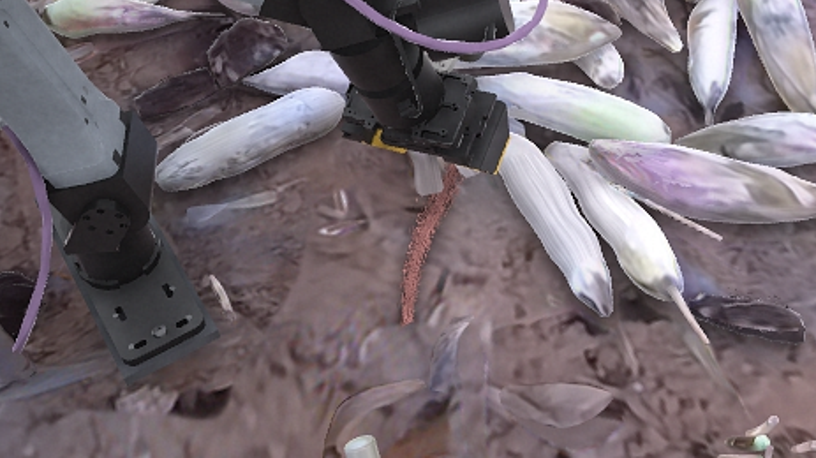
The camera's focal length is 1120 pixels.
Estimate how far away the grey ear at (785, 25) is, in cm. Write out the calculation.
True span ≈ 5.9 cm
Opposite edges: (752, 40), (805, 17)
Apparent span = √((805 − 752)² + (40 − 17)²) = 58 px
Distance from the camera = focal length × true span ÷ apparent span = 1120 × 5.9 ÷ 58 = 113.9 cm
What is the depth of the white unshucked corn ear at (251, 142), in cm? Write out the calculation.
True span ≈ 5.0 cm
Opposite edges: (239, 116), (260, 163)
Apparent span = √((260 − 239)² + (163 − 116)²) = 51 px
Distance from the camera = focal length × true span ÷ apparent span = 1120 × 5.0 ÷ 51 = 109.8 cm
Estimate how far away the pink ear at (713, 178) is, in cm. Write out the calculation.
True span ≈ 6.3 cm
Opposite edges: (704, 219), (719, 155)
Apparent span = √((719 − 704)² + (219 − 155)²) = 66 px
Distance from the camera = focal length × true span ÷ apparent span = 1120 × 6.3 ÷ 66 = 106.9 cm
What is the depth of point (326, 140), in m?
1.107
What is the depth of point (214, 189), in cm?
107.3
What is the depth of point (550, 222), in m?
1.027
